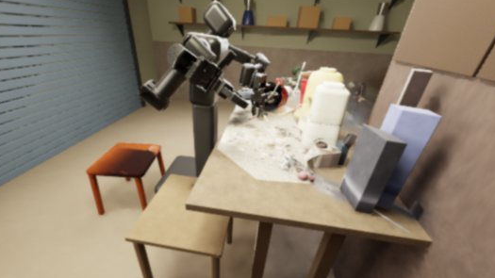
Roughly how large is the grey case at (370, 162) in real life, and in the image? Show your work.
True size ≈ 26.2 cm
Edge pixels: (350, 204), (386, 132)
Size in the image = √((386 - 350)² + (204 - 132)²) = 80 px
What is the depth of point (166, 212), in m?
0.942
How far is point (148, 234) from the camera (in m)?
0.838
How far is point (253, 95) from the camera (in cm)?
125.5
